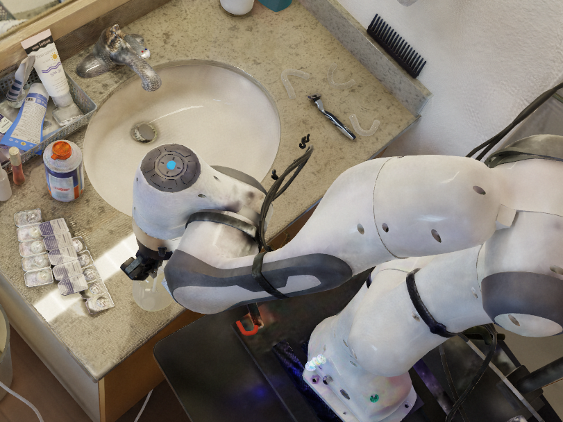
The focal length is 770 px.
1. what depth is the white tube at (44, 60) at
Its depth is about 146 cm.
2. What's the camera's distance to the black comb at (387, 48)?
165 cm from the camera.
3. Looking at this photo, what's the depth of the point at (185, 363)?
It's roughly 138 cm from the lens.
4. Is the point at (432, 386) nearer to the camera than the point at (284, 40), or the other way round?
Should be the point at (432, 386).
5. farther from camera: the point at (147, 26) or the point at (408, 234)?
Probably the point at (147, 26).
